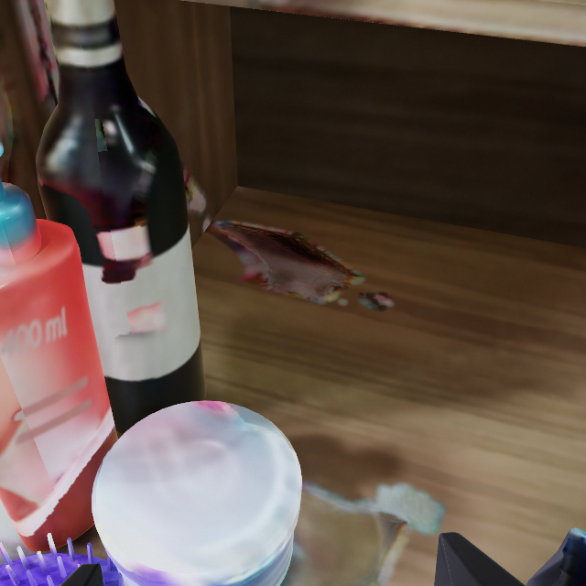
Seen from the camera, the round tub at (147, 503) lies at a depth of 11.8 in.
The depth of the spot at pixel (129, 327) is 13.4 in.
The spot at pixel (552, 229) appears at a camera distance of 22.0 in.
